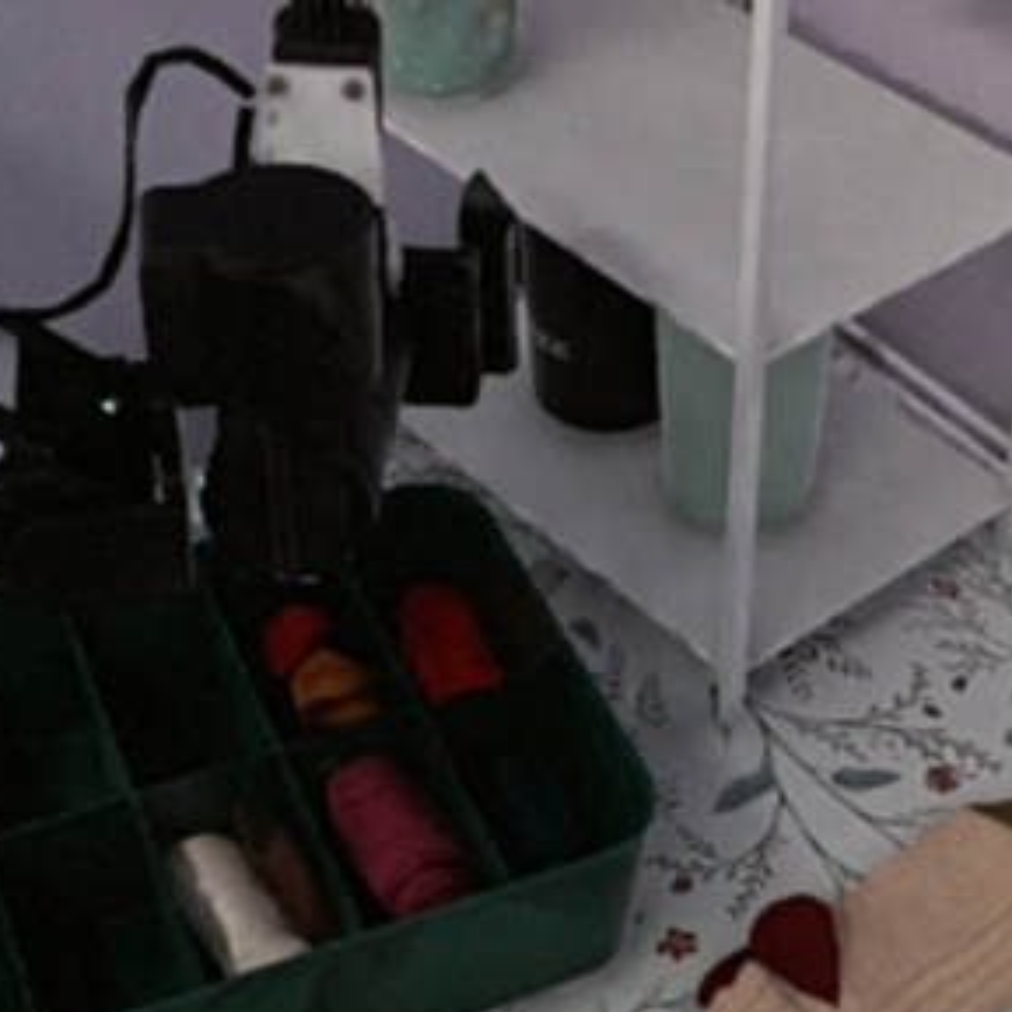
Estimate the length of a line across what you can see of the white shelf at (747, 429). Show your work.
Real span: about 31.9 cm
Edge pixels: (747, 14), (747, 671)
Span in pixels = 671 - 14 = 657 px
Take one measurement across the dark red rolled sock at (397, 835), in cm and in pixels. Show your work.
Real span: about 3.9 cm
Edge pixels: (353, 860), (440, 811)
Span in pixels = sqrt((440 - 353)^2 + (860 - 811)^2) = 100 px
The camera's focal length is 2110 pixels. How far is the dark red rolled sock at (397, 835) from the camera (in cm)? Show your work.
Depth = focal length * real span / span in pixels = 2110 * 3.9 / 100 = 82.3 cm
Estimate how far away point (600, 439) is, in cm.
105.4
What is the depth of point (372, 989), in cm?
78.8
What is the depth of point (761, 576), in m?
0.98
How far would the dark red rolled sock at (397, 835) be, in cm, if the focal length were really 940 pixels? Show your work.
Depth = focal length * real span / span in pixels = 940 * 3.9 / 100 = 36.7 cm
